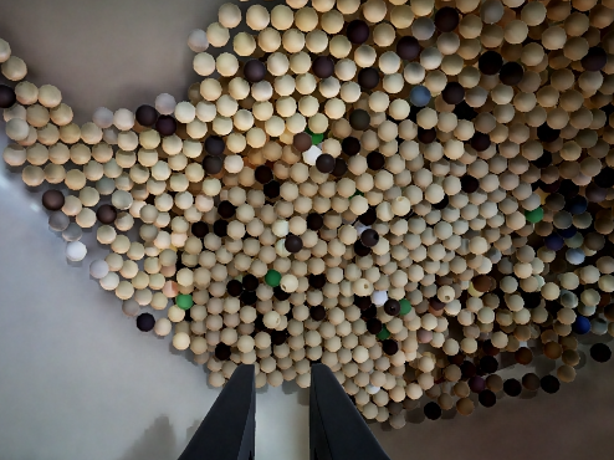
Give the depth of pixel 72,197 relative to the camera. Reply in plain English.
Its depth is about 15.6 cm.

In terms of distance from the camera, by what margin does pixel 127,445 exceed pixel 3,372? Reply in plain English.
By about 2.4 cm.

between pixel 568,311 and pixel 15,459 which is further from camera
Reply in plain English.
pixel 568,311

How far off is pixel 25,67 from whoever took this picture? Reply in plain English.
Close to 13.5 cm.

